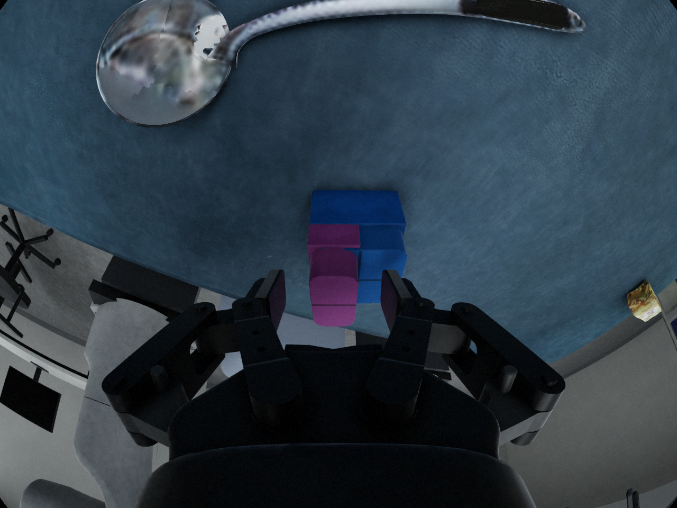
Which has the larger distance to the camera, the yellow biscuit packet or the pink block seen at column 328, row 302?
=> yellow biscuit packet
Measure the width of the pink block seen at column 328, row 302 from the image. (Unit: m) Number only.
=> 0.027
